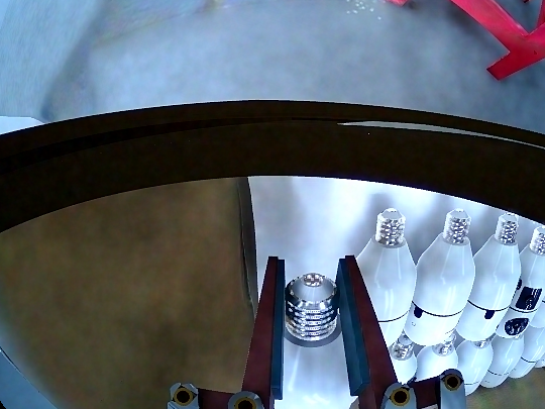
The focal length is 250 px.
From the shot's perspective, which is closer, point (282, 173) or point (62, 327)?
point (282, 173)

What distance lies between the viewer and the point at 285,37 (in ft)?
1.473

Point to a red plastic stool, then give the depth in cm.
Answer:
(494,21), 21.5 cm

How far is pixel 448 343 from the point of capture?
8.25 inches

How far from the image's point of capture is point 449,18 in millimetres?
338

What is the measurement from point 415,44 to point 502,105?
0.872ft

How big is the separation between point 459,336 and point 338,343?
31.5cm

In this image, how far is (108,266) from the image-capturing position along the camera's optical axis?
0.335 ft

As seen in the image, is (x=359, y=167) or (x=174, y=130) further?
(x=174, y=130)

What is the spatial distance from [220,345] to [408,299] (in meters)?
0.180

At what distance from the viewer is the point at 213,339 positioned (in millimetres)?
200

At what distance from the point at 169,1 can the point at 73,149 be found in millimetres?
668

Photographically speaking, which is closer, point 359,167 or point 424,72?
point 359,167

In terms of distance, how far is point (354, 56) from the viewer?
1.414 ft

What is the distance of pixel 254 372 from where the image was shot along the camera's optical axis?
2.59 inches

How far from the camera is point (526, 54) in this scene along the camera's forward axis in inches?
8.37

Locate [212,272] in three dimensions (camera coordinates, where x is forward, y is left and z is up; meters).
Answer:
(0.194, 0.050, -0.055)

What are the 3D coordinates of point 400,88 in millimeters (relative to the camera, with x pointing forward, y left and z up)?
(431, -266, 244)
